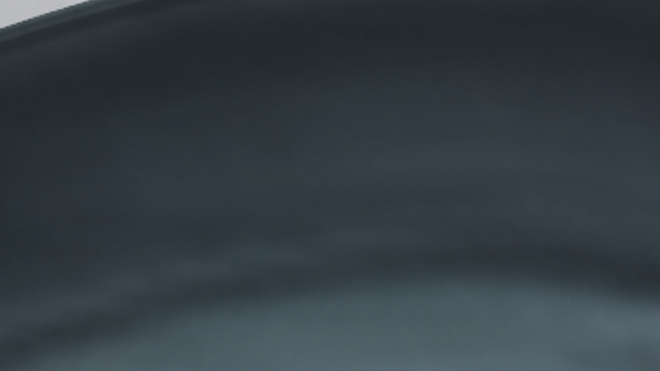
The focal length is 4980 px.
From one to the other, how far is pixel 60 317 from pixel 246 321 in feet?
0.075

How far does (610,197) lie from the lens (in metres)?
0.447

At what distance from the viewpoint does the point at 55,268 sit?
490mm

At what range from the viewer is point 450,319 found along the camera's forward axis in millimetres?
459

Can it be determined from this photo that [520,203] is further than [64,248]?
No

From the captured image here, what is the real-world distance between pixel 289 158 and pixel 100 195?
2.2 centimetres

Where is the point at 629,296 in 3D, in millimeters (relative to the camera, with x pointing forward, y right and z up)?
(444, 27, -10)

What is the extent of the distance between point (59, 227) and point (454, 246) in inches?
1.78

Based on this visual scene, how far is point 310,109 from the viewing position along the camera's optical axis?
1.536 ft

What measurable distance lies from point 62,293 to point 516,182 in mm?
56

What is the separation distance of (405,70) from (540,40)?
1.9 centimetres

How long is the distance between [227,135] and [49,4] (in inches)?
4.28

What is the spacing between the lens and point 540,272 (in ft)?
1.490

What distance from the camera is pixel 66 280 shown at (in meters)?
0.490

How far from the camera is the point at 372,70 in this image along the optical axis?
1.512ft

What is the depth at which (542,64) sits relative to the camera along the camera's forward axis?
1.458 ft

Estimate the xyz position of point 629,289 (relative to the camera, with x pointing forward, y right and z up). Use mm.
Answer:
(445, 27, -9)

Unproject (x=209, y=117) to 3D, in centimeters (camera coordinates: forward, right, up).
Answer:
(47.5, -1.2, 0.7)

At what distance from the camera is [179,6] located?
472 millimetres
